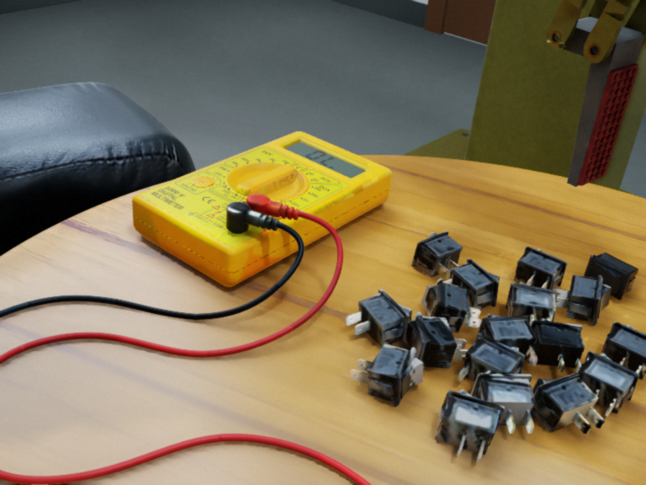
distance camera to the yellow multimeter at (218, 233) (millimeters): 350
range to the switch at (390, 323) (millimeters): 321
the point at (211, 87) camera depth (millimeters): 2084
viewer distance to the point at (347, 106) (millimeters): 2055
